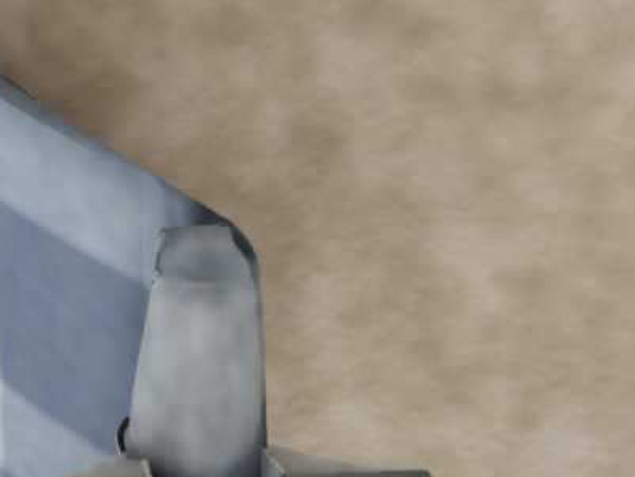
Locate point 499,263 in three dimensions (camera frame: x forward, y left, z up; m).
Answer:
(0.291, -0.022, -0.003)

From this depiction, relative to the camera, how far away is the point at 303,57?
282 millimetres

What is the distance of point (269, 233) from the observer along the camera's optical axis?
0.293 metres

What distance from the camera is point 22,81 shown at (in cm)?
28.8

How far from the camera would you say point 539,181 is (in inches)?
11.23

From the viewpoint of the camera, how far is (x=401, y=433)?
0.996ft

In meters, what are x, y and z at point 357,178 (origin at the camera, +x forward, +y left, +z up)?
(0.288, -0.005, 0.007)

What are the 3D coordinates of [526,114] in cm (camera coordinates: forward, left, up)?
(28.2, -2.5, 1.5)

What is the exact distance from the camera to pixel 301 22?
0.280m

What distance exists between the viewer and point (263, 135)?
0.942ft

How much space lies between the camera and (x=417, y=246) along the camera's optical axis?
0.291 metres

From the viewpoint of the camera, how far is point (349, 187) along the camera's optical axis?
0.289 meters
